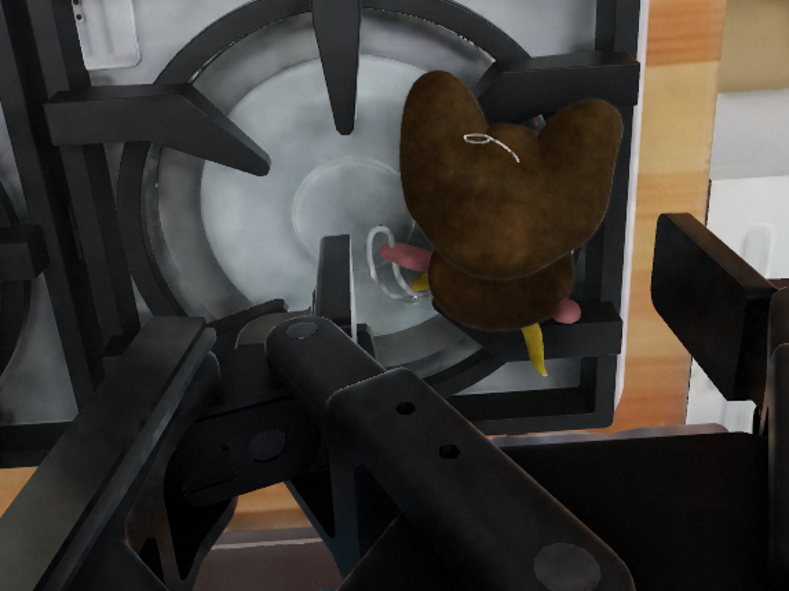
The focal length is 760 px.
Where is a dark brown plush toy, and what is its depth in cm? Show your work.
Pixel: (521, 197)
Endpoints: (401, 191), (589, 241)
Size in pixels = sqrt((589 - 401)^2 + (241 - 191)^2) = 195 px
Physical size ≈ 3.9 cm
Depth = focal length * physical size / size in pixels = 760 * 3.9 / 195 = 15.2 cm
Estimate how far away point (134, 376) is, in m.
0.10
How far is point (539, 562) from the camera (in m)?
0.07
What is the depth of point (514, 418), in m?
0.21
